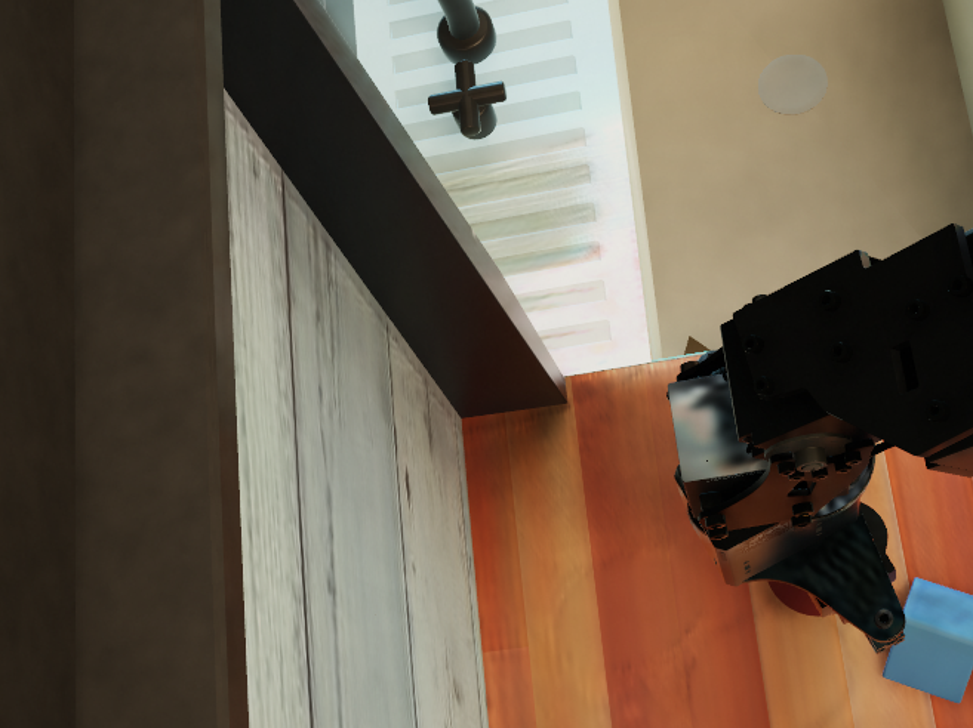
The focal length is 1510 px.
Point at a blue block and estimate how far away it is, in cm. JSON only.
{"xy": [948, 648], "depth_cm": 55.1}
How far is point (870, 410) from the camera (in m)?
0.34
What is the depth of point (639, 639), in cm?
59.4
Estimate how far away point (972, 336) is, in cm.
31.6
